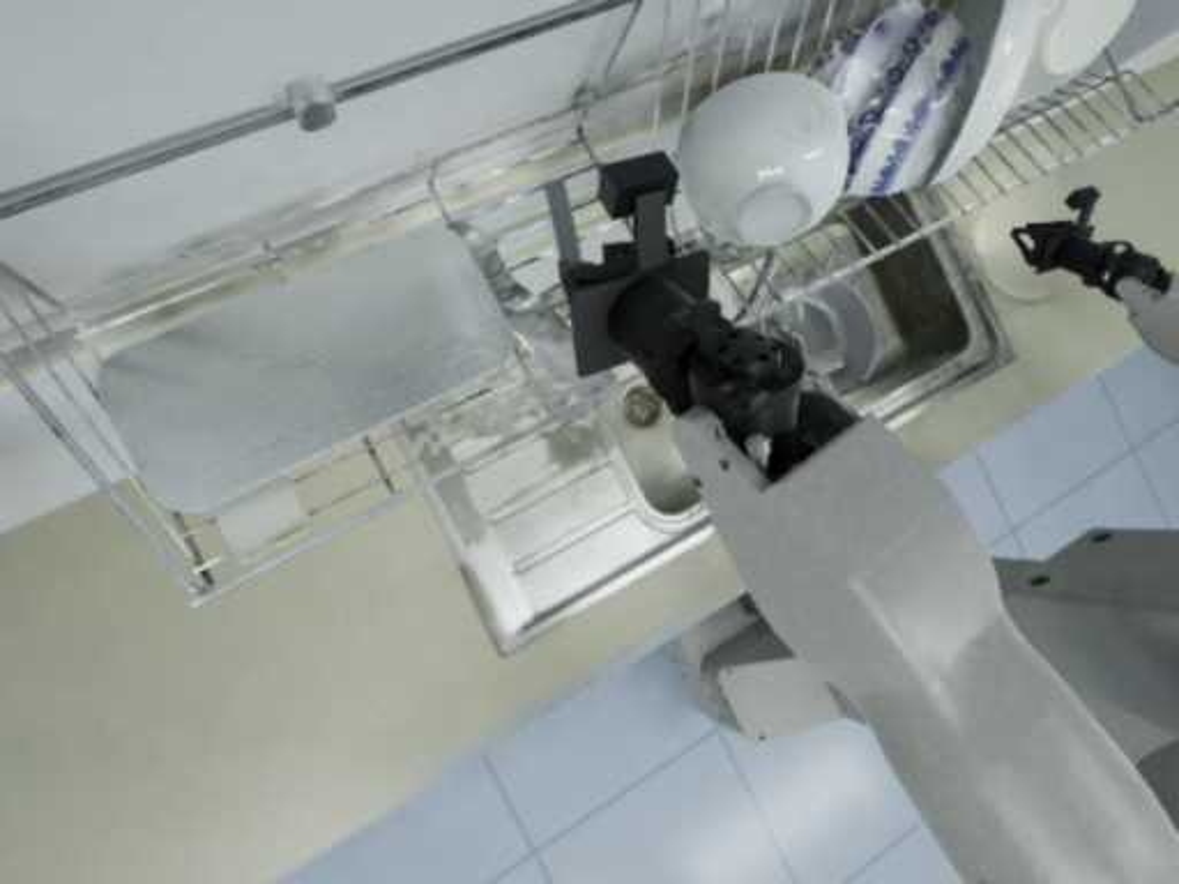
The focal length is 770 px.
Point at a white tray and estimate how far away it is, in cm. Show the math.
Pixel: (440, 325)
Endpoints: (126, 448), (483, 278)
Span in pixels = sqrt((483 - 126)**2 + (448 - 278)**2) = 395 px
Real span ~ 26.4 cm
Depth = focal length * real span / span in pixels = 770 * 26.4 / 395 = 51.5 cm
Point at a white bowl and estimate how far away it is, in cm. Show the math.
Pixel: (795, 141)
Endpoints: (763, 73), (763, 246)
Span in pixels = 246 - 73 = 173 px
Real span ~ 12.5 cm
Depth = focal length * real span / span in pixels = 770 * 12.5 / 173 = 55.6 cm
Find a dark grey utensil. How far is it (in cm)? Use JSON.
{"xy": [558, 201], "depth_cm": 63.1}
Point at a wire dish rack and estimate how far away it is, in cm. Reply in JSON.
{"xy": [316, 95], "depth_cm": 41.9}
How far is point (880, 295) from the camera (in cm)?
171.5
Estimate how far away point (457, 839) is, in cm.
199.2
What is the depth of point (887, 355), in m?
1.72
